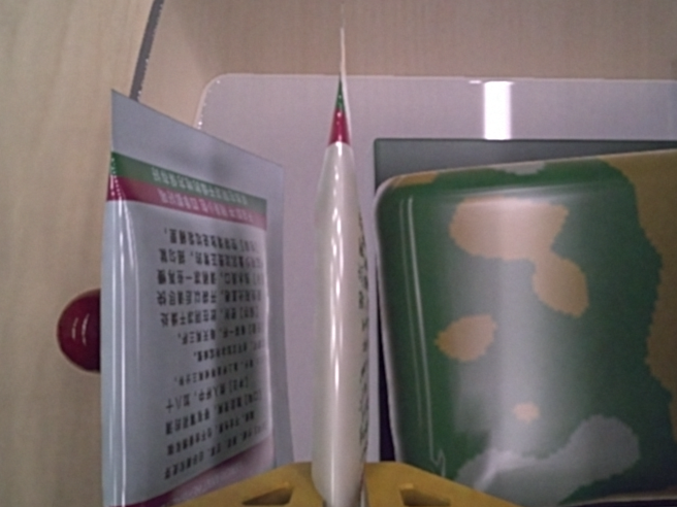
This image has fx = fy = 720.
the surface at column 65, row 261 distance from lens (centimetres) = 19
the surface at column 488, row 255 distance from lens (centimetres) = 13
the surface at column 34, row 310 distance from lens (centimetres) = 19
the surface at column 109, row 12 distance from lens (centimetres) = 20
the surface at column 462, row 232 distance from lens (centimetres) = 13
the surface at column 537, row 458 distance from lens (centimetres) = 13
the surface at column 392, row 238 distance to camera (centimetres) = 13
